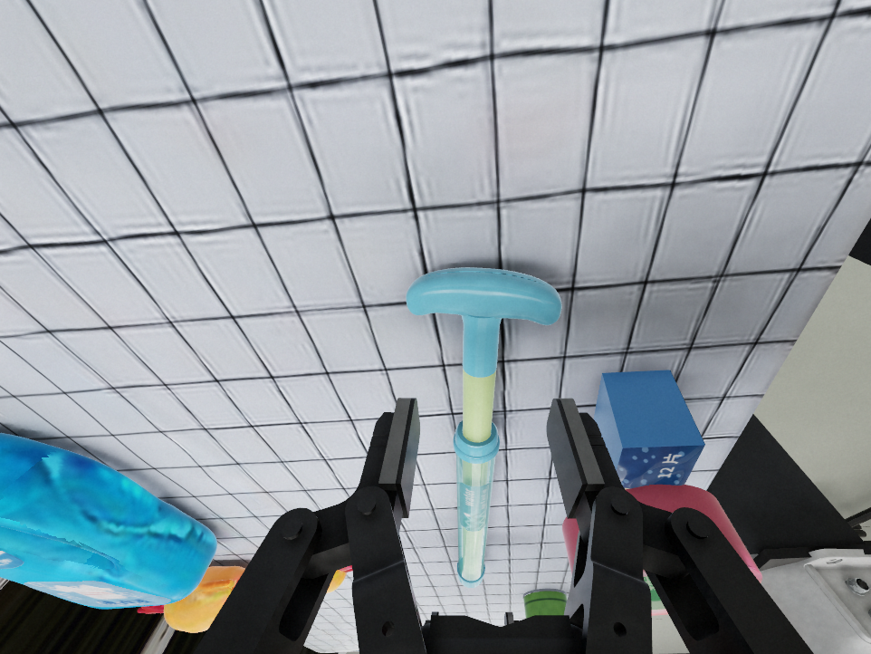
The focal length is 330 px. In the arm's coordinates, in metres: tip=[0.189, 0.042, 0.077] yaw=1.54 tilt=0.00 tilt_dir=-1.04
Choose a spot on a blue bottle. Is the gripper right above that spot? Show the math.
Blue bottle: at (111, 518)
Spot straight below the gripper: (479, 334)
Gap right in the picture ~ -0.298 m
Gap up in the picture ~ -0.175 m
Picture right, in the arm's axes = (cos(yaw), sin(yaw)) = (cos(1.54), sin(1.54)) = (0.031, 1.000)
Picture up, in the arm's axes = (-sin(yaw), cos(yaw)) = (-1.000, 0.031)
Move = gap right * picture right + gap up * picture up = -0.298 * (0.031, 1.000) + (-0.175) * (-1.000, 0.031) = (0.166, -0.303) m
Goal = tip + move = (0.189, 0.042) + (0.166, -0.303) = (0.355, -0.261) m
Length of the move = sqrt(0.166**2 + (-0.303)**2) = 0.345 m
Lined up (within 0.02 m)? 0.345 >= 0.02, so no
